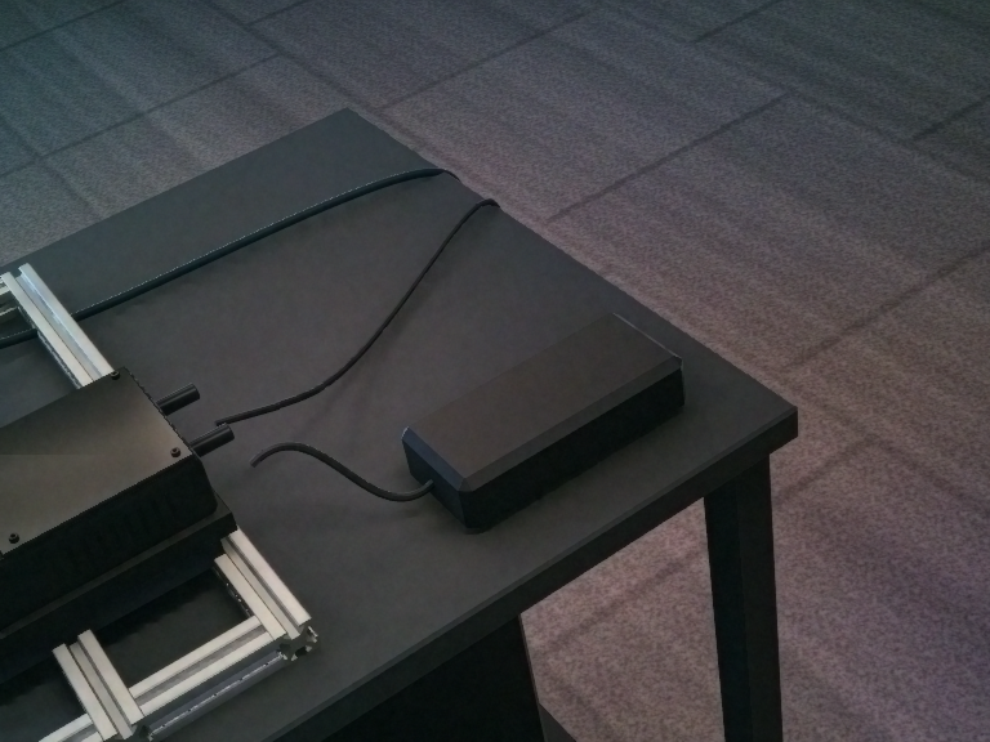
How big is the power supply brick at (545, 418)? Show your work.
Actual size ≈ 14.0 cm
Edges: (433, 482), (668, 350)
Apparent size = √((668 − 433)² + (482 − 350)²) = 270 px
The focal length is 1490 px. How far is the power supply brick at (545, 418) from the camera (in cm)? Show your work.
Distance from the camera = focal length × actual size / apparent size = 1490 × 14.0 / 270 = 77.3 cm
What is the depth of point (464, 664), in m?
1.10
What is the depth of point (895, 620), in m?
1.55
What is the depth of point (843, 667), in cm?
151.8
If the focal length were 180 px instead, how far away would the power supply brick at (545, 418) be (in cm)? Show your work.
Distance from the camera = focal length × actual size / apparent size = 180 × 14.0 / 270 = 9.3 cm
